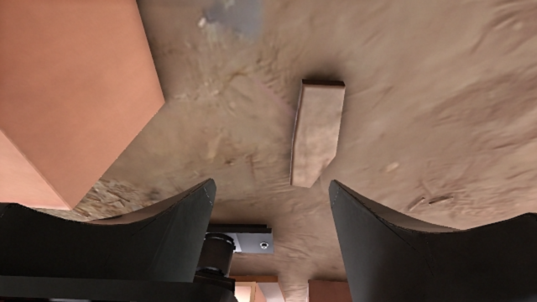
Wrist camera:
### What's the minimum gripper opening that fits around the wood strip seen at [320, 143], in centimetres?
around 5.3 cm

